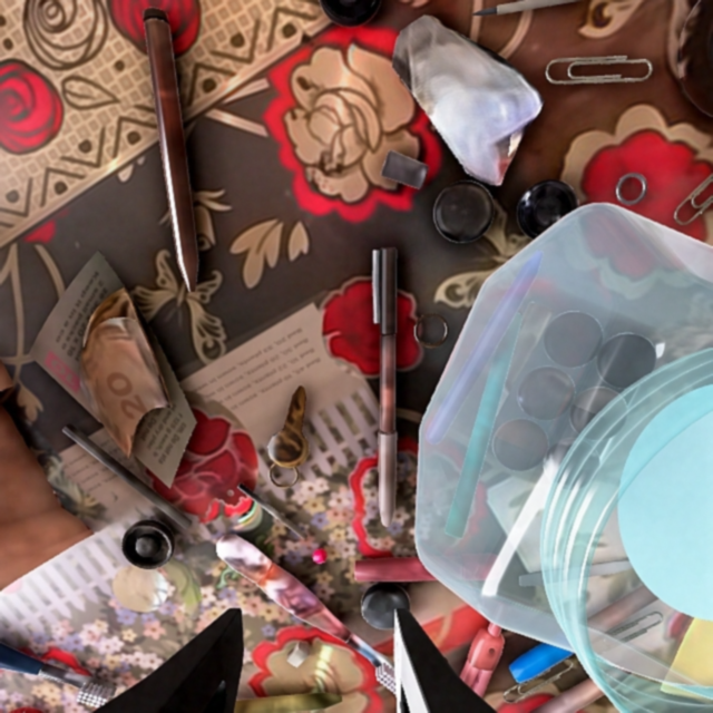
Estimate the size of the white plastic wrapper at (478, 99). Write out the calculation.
Actual size ≈ 6.7 cm
Opposite edges: (421, 17), (515, 151)
Size in pixels = √((515 - 421)² + (151 - 17)²) = 164 px
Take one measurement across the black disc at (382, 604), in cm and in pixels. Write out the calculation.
Actual size ≈ 2.6 cm
Opposite edges: (368, 622), (399, 586)
Size in pixels = √((399 - 368)² + (622 - 586)²) = 48 px
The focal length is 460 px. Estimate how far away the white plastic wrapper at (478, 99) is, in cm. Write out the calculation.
Depth = focal length × actual size / size in pixels = 460 × 6.7 / 164 = 18.8 cm
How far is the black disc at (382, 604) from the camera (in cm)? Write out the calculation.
Depth = focal length × actual size / size in pixels = 460 × 2.6 / 48 = 24.9 cm
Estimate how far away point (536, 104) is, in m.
0.19
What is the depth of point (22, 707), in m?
0.26
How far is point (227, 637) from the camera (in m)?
0.10
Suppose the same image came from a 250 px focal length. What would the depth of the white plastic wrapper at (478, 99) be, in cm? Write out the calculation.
Depth = focal length × actual size / size in pixels = 250 × 6.7 / 164 = 10.2 cm
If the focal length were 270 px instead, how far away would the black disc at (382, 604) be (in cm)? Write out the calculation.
Depth = focal length × actual size / size in pixels = 270 × 2.6 / 48 = 14.6 cm
